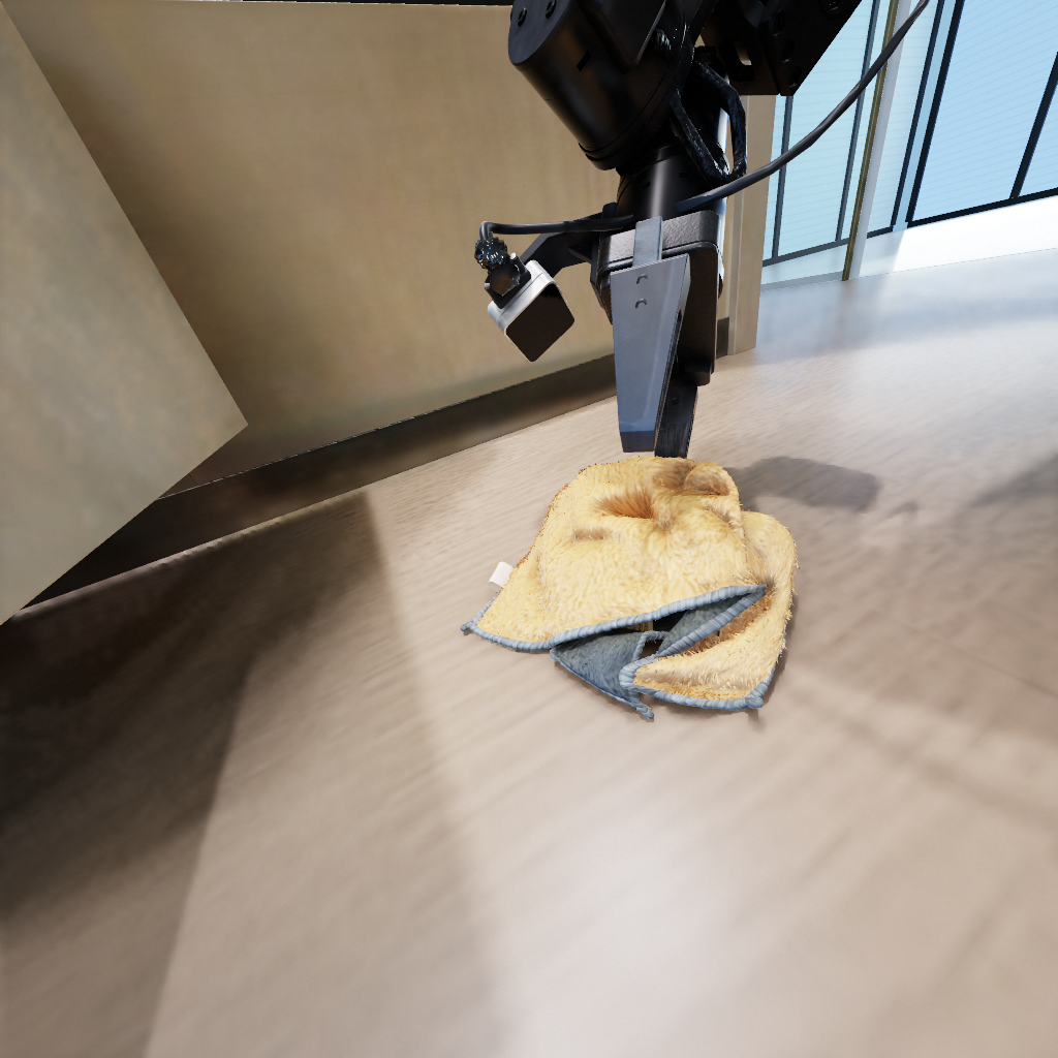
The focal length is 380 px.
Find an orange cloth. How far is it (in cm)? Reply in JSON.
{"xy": [625, 576], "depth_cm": 17.0}
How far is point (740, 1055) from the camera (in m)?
0.079
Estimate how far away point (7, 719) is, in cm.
22.4
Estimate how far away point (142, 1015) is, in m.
0.104
